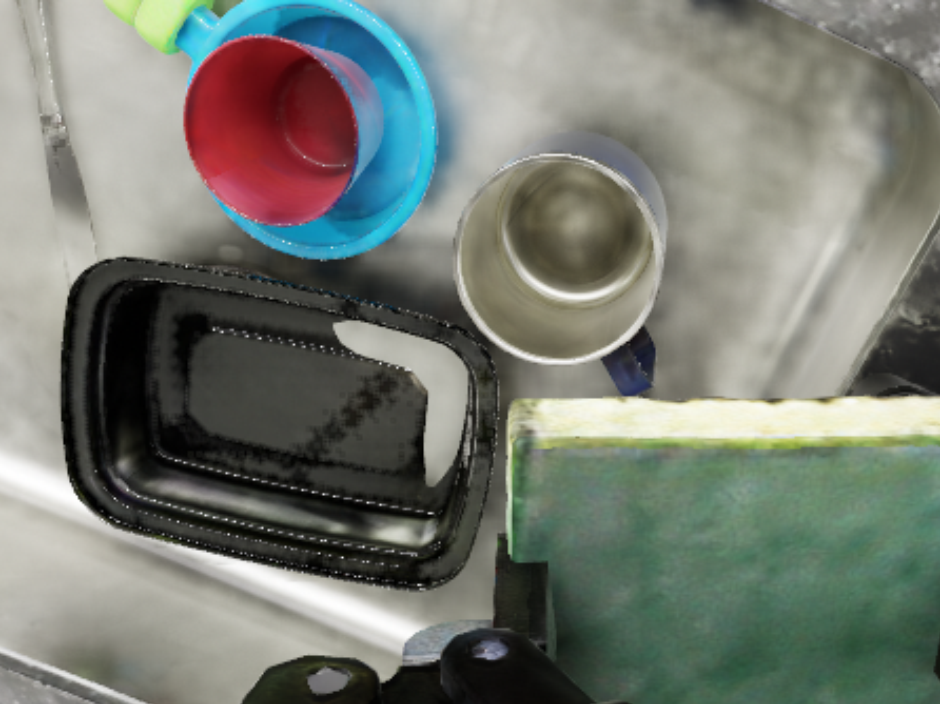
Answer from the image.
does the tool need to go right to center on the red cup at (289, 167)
No.
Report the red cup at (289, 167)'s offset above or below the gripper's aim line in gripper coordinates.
Up 4.5 centimeters.
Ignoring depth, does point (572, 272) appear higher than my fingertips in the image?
Yes.
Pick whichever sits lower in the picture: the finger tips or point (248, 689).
Point (248, 689).
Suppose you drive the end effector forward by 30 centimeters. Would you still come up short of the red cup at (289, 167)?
Yes.
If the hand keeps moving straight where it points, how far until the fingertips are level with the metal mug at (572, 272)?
36.7 centimeters.
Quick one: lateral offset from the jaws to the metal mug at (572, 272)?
Left 0.9 centimeters.
